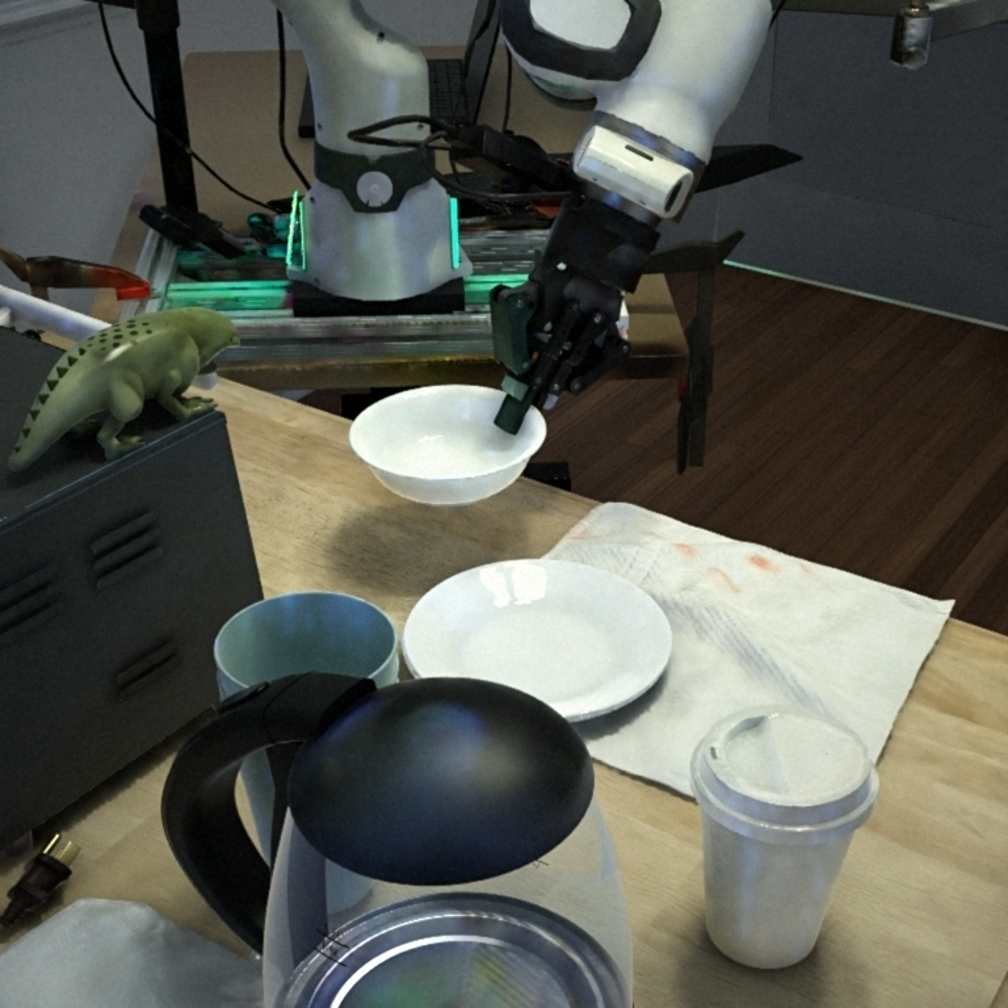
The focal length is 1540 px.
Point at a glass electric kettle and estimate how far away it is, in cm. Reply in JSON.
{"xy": [525, 899], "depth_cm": 57.9}
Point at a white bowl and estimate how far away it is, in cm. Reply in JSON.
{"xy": [454, 466], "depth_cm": 110.3}
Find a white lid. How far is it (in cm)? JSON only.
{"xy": [750, 769], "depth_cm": 74.3}
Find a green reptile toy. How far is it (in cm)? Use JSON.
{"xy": [156, 341], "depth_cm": 82.7}
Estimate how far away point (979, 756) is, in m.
0.93
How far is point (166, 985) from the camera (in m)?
0.77
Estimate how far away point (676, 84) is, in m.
1.03
